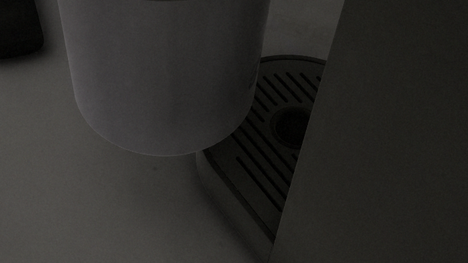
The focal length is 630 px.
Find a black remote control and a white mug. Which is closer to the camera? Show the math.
Black remote control: at (21, 26), depth ≈ 39.6 cm
White mug: at (186, 39), depth ≈ 22.7 cm
Depths: 22.7 < 39.6
Closer: white mug
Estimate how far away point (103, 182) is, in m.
0.348
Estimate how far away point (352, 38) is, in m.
0.179
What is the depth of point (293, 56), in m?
0.365
